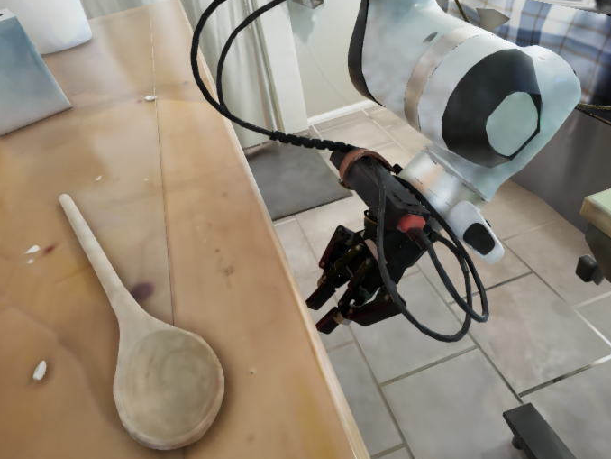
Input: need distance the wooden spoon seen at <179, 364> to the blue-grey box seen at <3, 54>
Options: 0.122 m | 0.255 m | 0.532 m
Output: 0.532 m
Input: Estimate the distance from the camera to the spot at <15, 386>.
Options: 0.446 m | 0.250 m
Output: 0.250 m
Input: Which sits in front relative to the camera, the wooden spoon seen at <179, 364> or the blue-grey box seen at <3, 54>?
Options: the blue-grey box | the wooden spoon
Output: the wooden spoon
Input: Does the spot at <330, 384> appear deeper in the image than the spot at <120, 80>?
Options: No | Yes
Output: No
